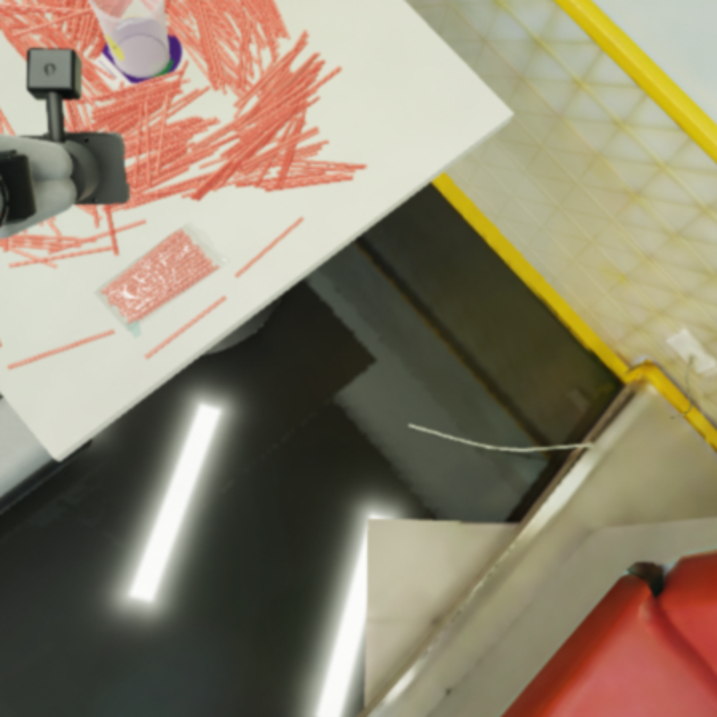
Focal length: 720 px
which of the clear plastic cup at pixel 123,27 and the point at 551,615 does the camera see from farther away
point at 551,615

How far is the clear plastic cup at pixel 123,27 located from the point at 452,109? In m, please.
0.47

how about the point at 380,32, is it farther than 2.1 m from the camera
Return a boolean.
false

